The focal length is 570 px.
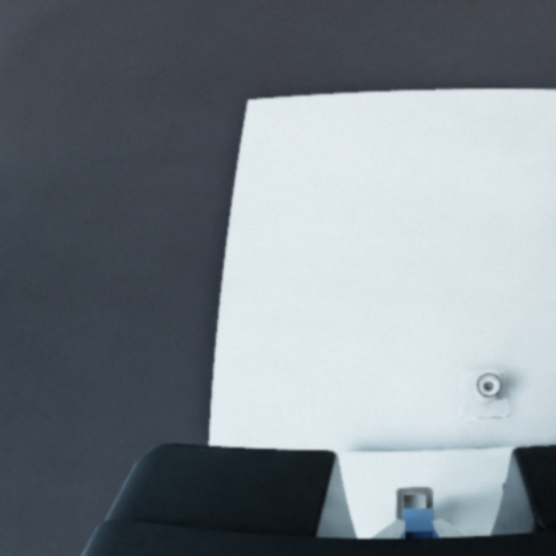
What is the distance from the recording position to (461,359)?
0.645ft

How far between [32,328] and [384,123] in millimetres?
188

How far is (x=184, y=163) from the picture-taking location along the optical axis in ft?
0.88

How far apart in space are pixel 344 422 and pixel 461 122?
13.9 cm

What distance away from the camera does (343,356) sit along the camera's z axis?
208 mm

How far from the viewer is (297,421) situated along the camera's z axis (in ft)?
0.66

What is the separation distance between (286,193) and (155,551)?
20.8 cm

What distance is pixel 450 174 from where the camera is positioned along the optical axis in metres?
0.23

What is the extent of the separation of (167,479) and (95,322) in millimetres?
209

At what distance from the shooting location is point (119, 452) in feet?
0.72

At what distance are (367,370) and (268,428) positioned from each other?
42mm

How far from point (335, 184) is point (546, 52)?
0.435 ft

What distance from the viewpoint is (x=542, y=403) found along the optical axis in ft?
0.60

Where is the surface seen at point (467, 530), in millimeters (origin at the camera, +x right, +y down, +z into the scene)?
(59, 84, 166)

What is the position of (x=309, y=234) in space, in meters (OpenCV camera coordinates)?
(0.013, -0.017, 0.230)

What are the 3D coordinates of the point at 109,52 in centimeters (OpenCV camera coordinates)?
(-10.6, -13.2, 31.6)

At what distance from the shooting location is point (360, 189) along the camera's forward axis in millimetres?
233

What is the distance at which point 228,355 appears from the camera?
0.716 feet
